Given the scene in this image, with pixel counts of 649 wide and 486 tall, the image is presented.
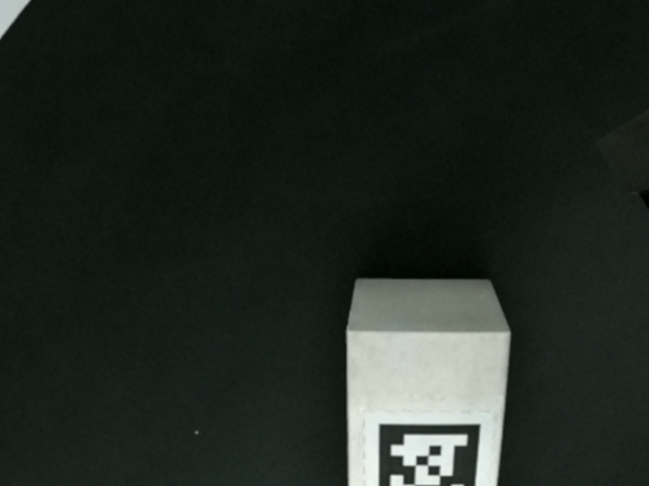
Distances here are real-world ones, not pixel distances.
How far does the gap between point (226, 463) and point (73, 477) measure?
4.7 centimetres

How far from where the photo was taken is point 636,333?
5.93 inches

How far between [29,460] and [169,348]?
0.204 ft

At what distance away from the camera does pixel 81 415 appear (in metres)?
0.172

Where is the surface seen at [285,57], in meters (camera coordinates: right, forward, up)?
(-0.009, 0.142, 0.039)

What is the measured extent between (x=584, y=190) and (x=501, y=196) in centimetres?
1.9

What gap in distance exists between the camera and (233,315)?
0.522ft

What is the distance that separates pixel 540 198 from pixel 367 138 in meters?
0.040

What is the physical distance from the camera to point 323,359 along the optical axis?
160mm

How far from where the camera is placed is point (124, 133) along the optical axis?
0.492 feet

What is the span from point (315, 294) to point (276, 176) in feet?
0.093

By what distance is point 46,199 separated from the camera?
157 mm

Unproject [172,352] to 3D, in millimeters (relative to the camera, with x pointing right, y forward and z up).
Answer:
(-37, 164, -27)

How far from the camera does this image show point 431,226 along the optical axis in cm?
14.9

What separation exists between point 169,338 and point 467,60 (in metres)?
0.094

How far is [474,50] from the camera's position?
0.450 feet

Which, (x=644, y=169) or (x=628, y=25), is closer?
(x=644, y=169)

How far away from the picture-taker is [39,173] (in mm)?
155

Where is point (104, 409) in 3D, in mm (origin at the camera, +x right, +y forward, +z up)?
(-57, 171, -44)
